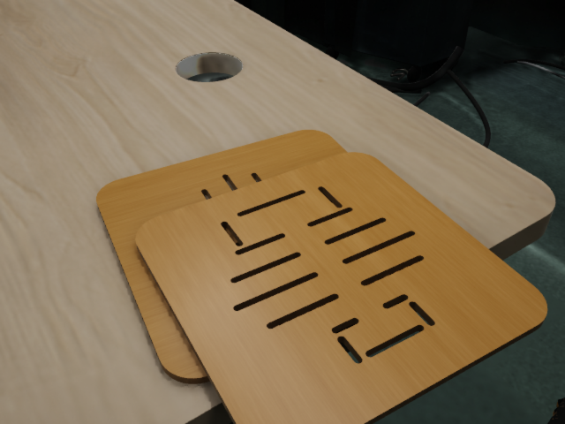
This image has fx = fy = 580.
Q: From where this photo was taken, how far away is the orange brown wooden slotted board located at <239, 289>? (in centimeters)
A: 24.7 centimeters
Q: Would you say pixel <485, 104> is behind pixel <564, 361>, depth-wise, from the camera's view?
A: yes
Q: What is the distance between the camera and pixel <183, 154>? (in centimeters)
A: 34.2 centimeters
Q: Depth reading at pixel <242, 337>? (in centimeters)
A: 22.8 centimeters
